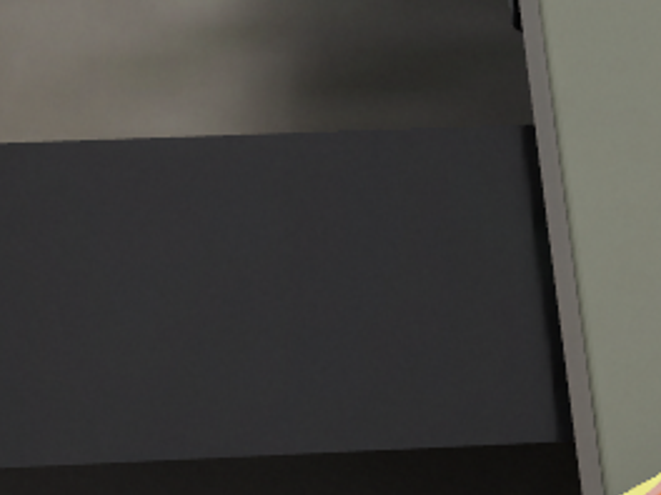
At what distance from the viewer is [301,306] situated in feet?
1.001

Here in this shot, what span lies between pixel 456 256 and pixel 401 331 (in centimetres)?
1.4

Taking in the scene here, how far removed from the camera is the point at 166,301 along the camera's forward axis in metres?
0.306

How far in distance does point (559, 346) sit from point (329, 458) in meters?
0.035

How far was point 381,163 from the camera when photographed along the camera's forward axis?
0.316 metres

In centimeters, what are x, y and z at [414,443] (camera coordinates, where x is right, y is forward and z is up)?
(1.1, 29.4, -2.6)

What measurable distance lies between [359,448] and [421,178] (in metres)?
0.042

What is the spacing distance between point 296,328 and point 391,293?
1.4cm

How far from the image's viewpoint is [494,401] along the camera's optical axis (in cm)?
29.7

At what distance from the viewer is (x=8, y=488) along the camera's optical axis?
0.987ft

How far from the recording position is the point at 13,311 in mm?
306

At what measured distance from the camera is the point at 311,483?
11.92 inches

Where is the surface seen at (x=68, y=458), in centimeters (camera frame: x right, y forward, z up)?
(-3.4, 29.5, -2.7)

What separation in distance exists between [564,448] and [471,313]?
0.075 ft

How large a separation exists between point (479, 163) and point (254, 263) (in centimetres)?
3.5

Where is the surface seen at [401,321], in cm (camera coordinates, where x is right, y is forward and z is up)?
(1.0, 30.3, -1.0)

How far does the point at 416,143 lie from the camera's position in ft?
1.041

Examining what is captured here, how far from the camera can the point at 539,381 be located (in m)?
0.298
